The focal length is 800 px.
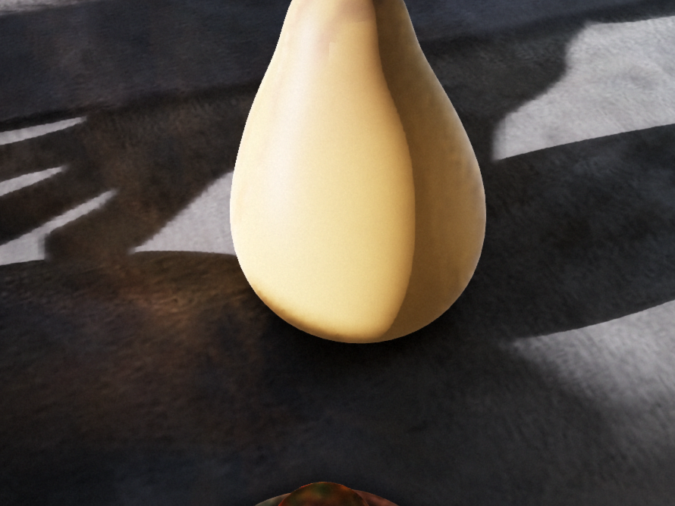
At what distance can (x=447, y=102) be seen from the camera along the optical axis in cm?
21.6

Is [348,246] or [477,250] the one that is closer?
[348,246]

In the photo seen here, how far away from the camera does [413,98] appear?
204 mm

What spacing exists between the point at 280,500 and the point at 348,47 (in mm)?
112

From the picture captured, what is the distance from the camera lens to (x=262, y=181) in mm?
212

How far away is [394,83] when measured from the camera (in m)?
0.201

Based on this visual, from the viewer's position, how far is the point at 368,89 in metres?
0.199

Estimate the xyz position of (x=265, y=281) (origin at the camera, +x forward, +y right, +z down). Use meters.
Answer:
(0.219, -0.020, 0.008)

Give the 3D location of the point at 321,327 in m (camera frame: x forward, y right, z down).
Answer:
(0.217, -0.004, 0.020)

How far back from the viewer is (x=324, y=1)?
0.196m

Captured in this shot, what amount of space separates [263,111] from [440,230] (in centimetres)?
5.7

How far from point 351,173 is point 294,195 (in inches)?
0.63

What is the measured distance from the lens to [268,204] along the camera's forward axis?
21.1cm

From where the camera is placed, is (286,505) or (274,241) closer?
(286,505)

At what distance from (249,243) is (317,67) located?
52mm

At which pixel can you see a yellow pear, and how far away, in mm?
(376, 120), 201 mm

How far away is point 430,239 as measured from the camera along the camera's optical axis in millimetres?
208
